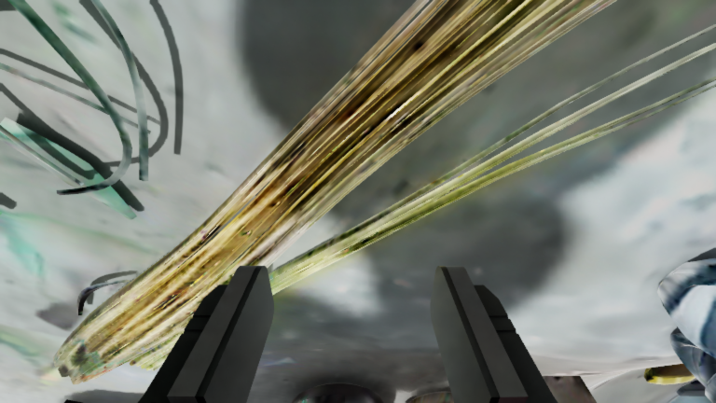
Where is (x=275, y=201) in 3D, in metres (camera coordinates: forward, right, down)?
(0.165, -0.047, 0.000)

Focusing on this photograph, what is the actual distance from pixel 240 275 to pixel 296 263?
5.34 inches

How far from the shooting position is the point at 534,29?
126 mm

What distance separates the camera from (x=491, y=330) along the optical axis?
63mm

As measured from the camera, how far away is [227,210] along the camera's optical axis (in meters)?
0.178

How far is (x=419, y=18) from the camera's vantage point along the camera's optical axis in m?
0.123

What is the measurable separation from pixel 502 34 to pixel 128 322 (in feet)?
0.992

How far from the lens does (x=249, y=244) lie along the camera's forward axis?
0.183 m

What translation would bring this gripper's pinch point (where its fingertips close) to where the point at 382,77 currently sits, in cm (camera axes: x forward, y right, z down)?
(4.6, 1.3, -8.5)

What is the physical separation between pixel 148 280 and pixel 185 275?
0.113 ft

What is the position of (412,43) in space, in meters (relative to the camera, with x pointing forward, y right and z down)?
(0.125, 0.023, -0.068)

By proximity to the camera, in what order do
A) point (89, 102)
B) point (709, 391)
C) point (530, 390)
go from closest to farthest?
point (530, 390)
point (89, 102)
point (709, 391)

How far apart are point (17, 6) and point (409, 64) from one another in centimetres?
15.4

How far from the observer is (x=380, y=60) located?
0.130 m

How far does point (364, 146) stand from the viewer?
0.480ft

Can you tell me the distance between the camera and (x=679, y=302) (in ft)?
0.680

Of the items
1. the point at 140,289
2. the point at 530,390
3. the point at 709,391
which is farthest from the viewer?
the point at 709,391

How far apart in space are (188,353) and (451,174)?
0.501 feet

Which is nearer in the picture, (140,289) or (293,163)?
(293,163)

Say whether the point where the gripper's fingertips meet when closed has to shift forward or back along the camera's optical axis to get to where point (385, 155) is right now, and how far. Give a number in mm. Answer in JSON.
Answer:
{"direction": "forward", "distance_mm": 70}

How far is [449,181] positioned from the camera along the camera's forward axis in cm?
17.8

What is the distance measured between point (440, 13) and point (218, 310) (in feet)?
0.436

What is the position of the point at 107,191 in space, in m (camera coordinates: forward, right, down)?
(0.173, -0.149, -0.006)

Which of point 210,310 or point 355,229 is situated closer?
point 210,310

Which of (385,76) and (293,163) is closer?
(385,76)

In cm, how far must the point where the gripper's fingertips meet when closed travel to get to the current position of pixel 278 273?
14.4

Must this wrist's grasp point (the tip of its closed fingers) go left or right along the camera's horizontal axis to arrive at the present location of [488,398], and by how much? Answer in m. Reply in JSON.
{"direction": "right", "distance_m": 0.025}
